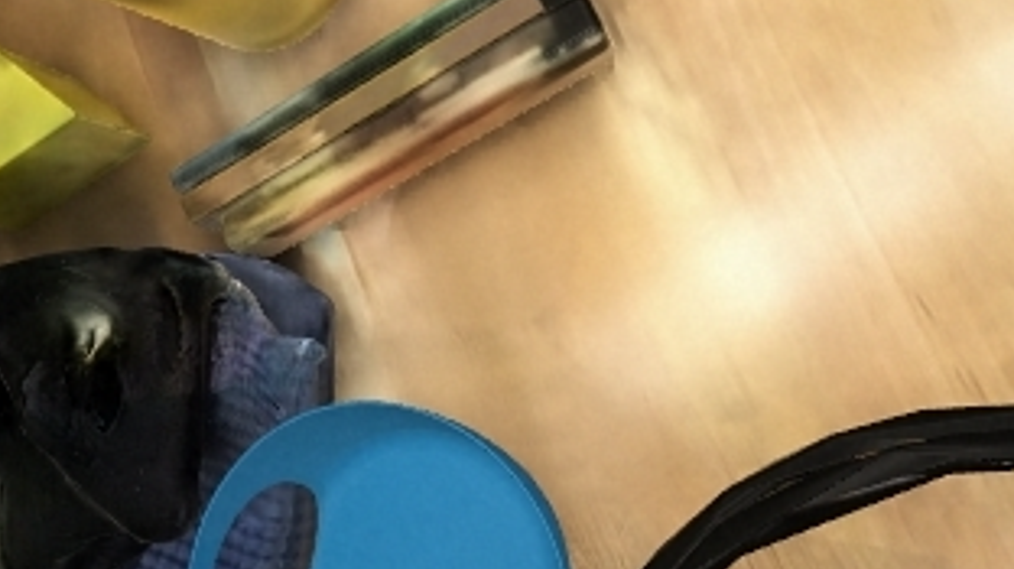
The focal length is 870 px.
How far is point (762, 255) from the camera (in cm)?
27.4
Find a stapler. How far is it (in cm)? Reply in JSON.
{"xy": [407, 73], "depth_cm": 28.2}
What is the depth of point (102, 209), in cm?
34.1
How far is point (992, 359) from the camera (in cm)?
25.5
